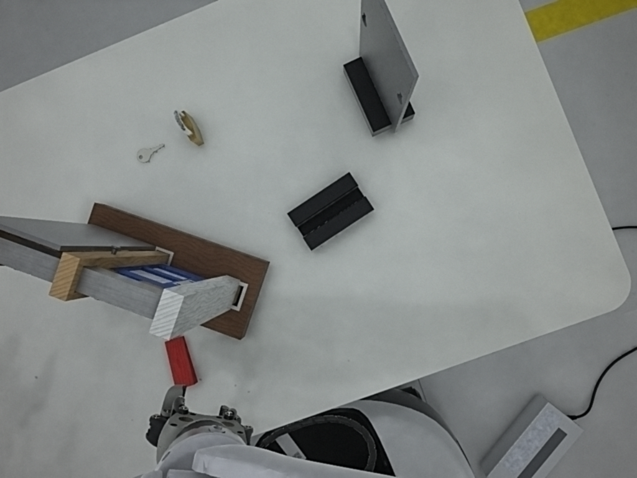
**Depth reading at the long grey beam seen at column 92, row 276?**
15.9 inches

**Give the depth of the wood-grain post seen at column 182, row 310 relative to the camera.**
15.5 inches

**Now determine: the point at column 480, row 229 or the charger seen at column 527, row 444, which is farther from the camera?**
the charger seen at column 527, row 444

